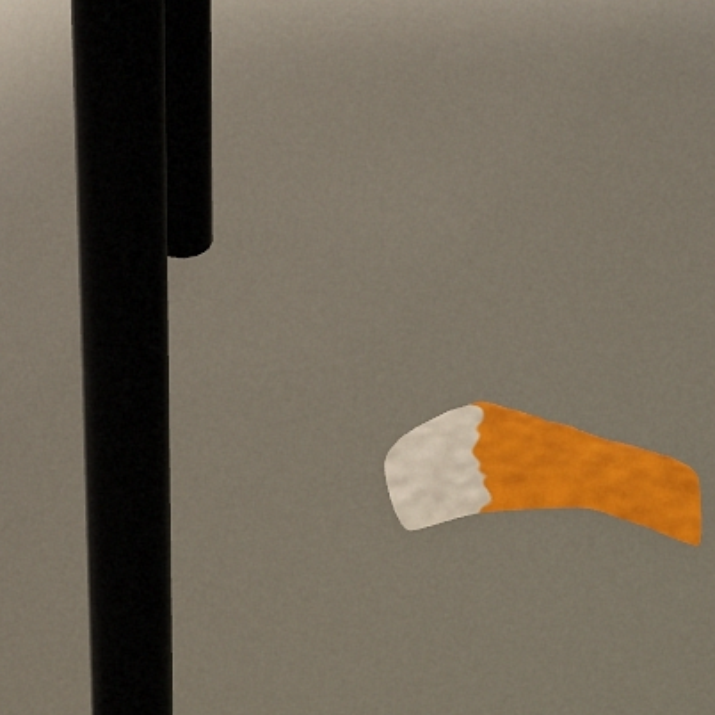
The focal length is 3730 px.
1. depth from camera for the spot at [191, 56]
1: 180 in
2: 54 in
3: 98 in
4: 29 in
2: 54 in
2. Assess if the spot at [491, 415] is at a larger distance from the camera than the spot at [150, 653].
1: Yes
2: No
1: Yes
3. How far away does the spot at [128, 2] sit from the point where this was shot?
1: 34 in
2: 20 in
1: 34 in
